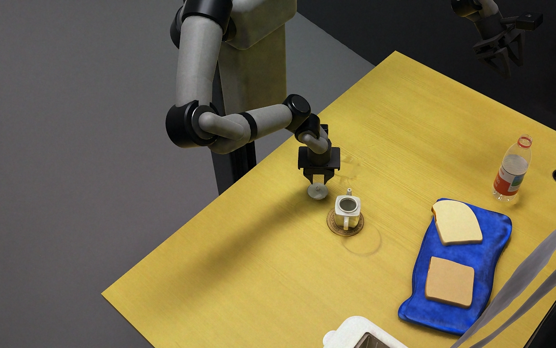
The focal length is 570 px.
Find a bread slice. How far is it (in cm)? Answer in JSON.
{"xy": [458, 278], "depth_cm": 128.4}
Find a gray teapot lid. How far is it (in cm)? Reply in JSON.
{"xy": [315, 192], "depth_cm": 148.1}
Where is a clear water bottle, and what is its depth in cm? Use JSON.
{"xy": [508, 171], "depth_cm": 137.0}
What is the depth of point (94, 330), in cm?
204.9
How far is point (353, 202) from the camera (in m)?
1.423
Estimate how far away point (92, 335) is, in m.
2.037
